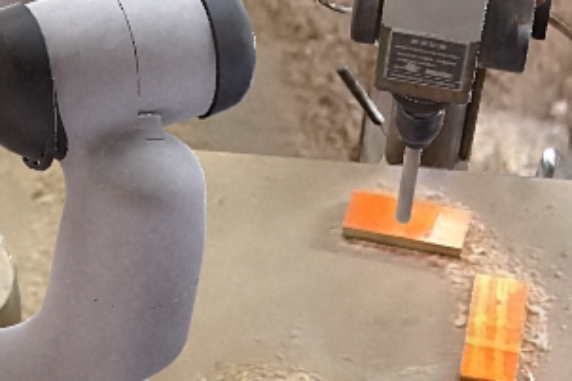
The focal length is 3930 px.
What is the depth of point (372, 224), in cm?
359.1
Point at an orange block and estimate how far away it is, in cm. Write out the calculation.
Location: (425, 230)
Edges: (346, 213), (465, 235)
Size in pixels = √((465 - 346)² + (235 - 213)²) = 121 px
Physical size ≈ 11.0 cm
Distance from the camera = focal length · physical size / size in pixels = 3930 · 11.0 / 121 = 357.3 cm
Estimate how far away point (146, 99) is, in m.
2.860
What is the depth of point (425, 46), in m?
3.189
